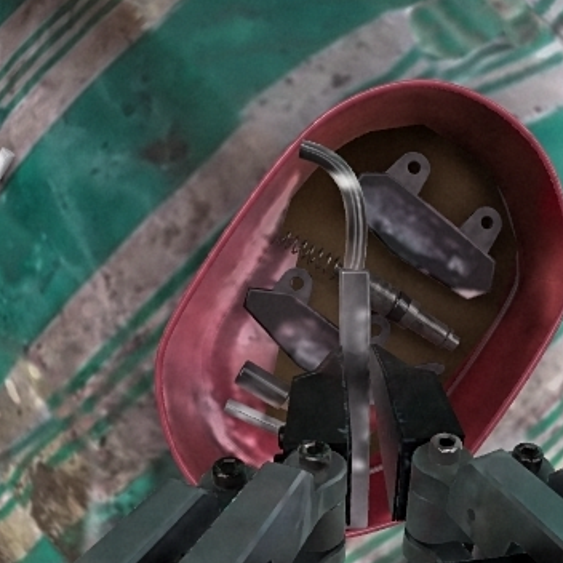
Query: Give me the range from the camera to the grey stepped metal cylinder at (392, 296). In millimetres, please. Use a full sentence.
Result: The camera sees the grey stepped metal cylinder at (392, 296) at a depth of 182 millimeters.
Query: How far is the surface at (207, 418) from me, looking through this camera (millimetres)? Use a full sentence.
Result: The surface at (207, 418) sits 202 millimeters from the camera.
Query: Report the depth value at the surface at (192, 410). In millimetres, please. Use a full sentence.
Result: The surface at (192, 410) has a depth from the camera of 193 millimeters.
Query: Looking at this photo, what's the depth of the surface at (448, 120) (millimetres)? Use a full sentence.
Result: In camera coordinates, the surface at (448, 120) has a depth of 181 millimeters.
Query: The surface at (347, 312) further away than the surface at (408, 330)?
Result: No.
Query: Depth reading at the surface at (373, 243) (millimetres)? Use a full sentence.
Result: The camera sees the surface at (373, 243) at a depth of 193 millimeters.
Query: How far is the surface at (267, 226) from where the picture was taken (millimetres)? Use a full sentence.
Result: The distance between the lens and the surface at (267, 226) is 196 millimeters.
